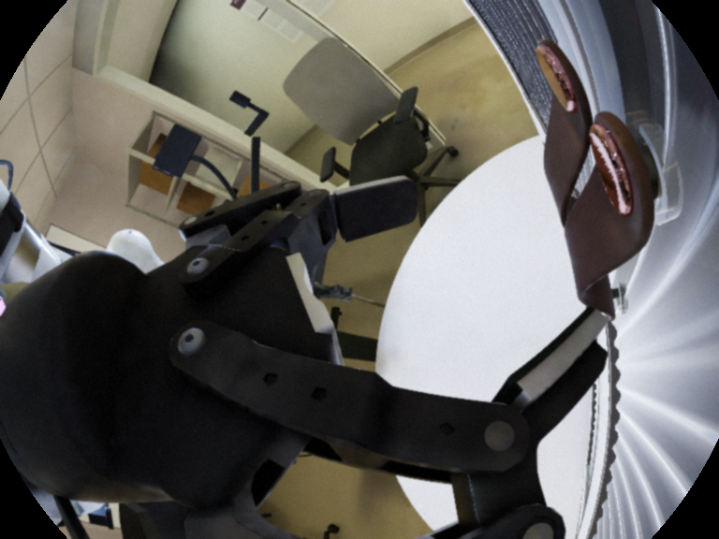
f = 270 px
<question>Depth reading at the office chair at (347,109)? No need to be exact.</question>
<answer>approx. 133 centimeters</answer>
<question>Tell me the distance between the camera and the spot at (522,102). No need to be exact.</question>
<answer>approx. 129 centimeters</answer>
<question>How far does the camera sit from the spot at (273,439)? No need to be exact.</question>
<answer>approx. 4 centimeters</answer>
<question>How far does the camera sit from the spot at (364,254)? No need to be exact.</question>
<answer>approx. 193 centimeters</answer>
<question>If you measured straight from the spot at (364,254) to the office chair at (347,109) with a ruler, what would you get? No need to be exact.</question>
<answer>approx. 98 centimeters</answer>
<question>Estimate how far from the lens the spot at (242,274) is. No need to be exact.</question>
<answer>approx. 7 centimeters</answer>
